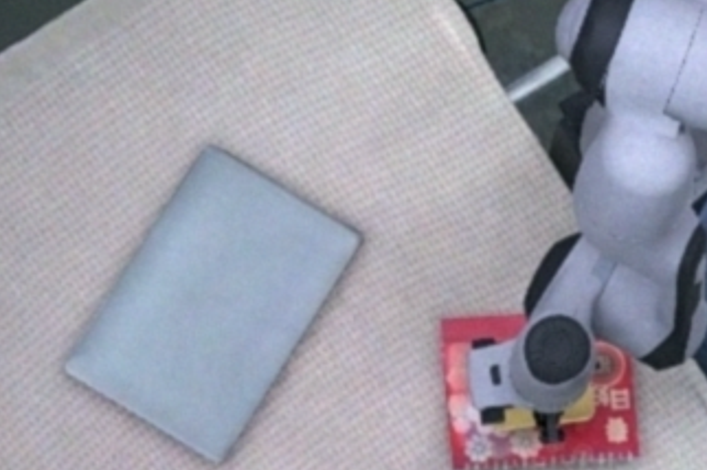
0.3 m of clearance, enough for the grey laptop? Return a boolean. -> True
